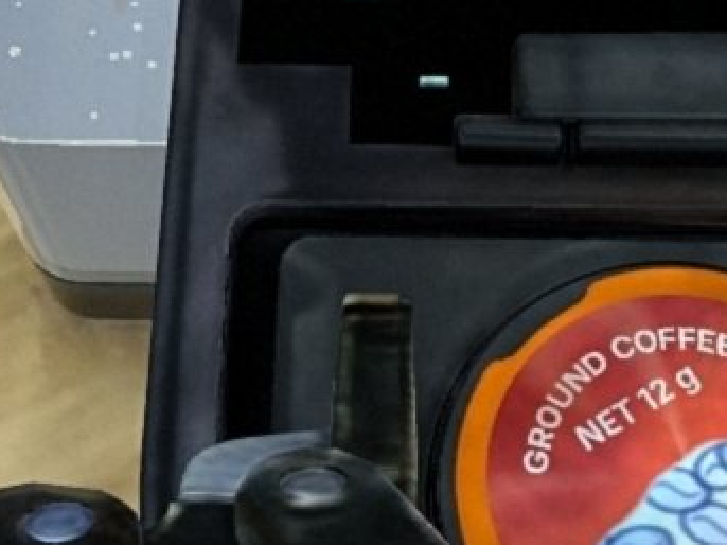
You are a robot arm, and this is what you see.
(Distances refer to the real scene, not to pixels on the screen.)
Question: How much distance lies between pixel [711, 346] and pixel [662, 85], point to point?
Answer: 3.3 cm.

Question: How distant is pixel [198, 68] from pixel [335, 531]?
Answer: 9.7 cm.

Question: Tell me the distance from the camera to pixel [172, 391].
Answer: 18.2 cm.

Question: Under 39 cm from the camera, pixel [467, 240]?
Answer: Yes.

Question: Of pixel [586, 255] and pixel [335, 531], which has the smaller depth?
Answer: Pixel [335, 531].

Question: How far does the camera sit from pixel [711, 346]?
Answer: 18.0 cm.

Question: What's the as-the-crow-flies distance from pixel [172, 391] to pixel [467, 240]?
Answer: 3.9 cm.

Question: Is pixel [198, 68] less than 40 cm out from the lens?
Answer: Yes.

